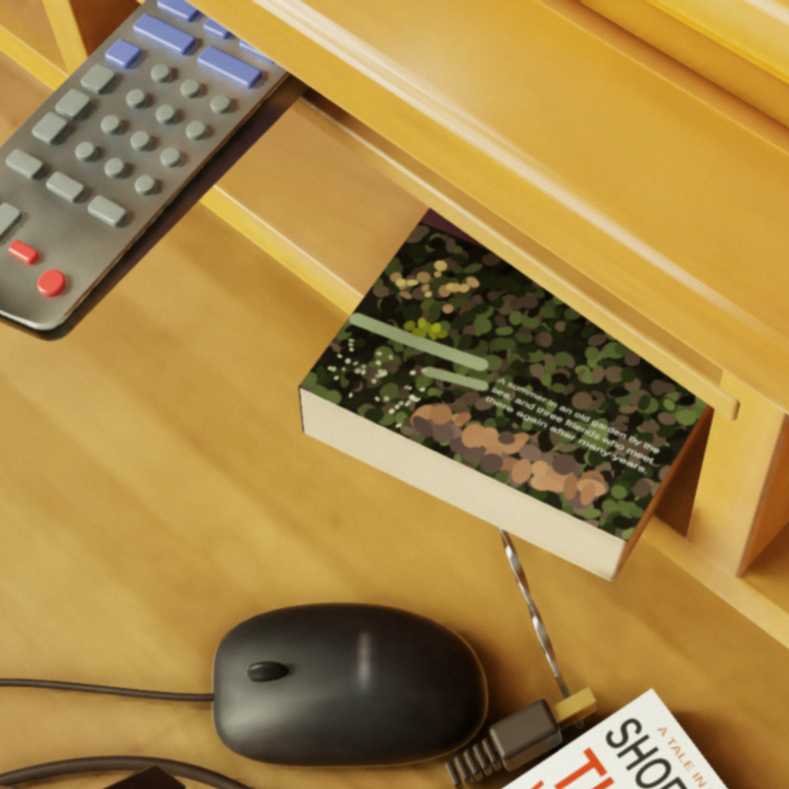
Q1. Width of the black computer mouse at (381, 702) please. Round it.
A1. Approximately 6 cm

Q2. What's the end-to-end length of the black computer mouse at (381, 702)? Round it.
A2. Approximately 10 cm

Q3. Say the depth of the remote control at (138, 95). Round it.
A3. Approximately 40 cm

